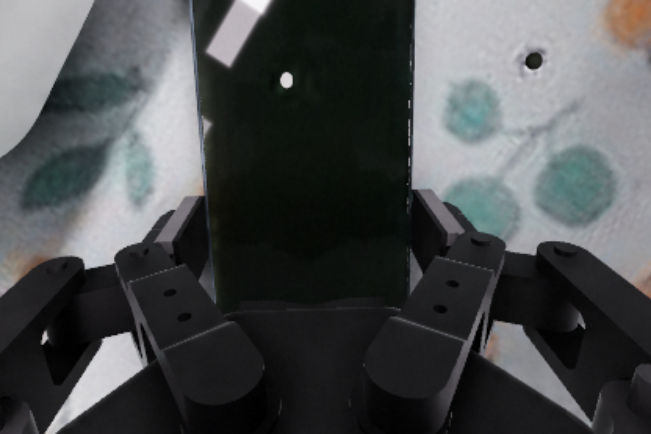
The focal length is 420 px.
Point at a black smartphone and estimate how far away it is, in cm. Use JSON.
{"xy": [348, 69], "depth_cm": 13.7}
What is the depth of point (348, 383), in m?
0.068
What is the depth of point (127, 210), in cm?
15.4
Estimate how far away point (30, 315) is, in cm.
8.5
